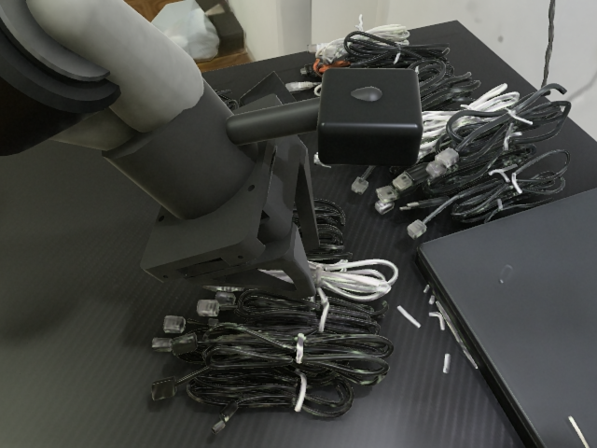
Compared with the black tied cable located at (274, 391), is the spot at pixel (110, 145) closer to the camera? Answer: yes
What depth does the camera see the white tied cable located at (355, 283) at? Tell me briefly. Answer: Close to 29.7cm.
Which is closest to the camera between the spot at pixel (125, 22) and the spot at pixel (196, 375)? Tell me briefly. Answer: The spot at pixel (125, 22) is in front.
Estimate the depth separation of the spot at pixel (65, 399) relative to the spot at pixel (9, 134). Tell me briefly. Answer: 14.2cm, approximately.
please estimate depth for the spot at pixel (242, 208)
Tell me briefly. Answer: Depth: 20.2cm.
